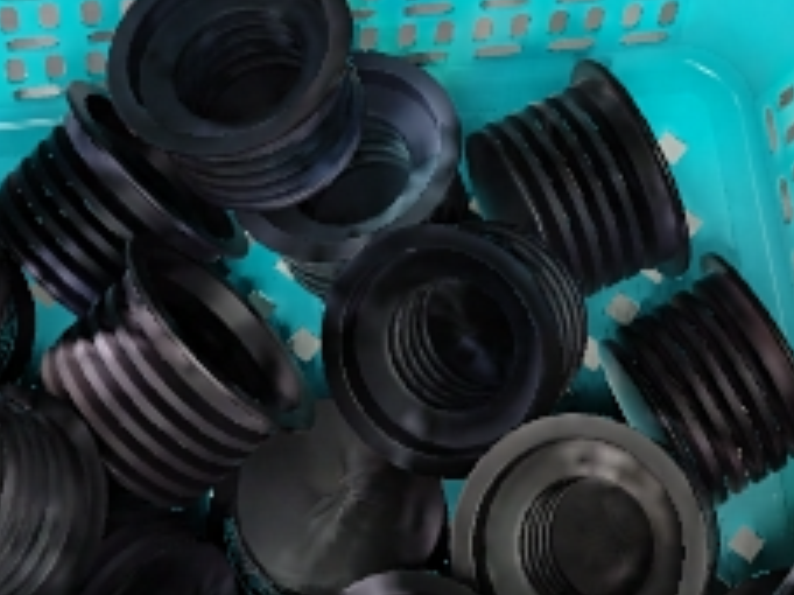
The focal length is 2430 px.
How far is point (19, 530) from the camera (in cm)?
32.2
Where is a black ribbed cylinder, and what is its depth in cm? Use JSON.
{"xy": [397, 365], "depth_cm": 36.5}
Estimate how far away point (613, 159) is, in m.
0.38
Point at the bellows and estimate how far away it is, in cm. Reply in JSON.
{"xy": [194, 337], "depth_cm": 36.9}
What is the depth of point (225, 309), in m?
0.37
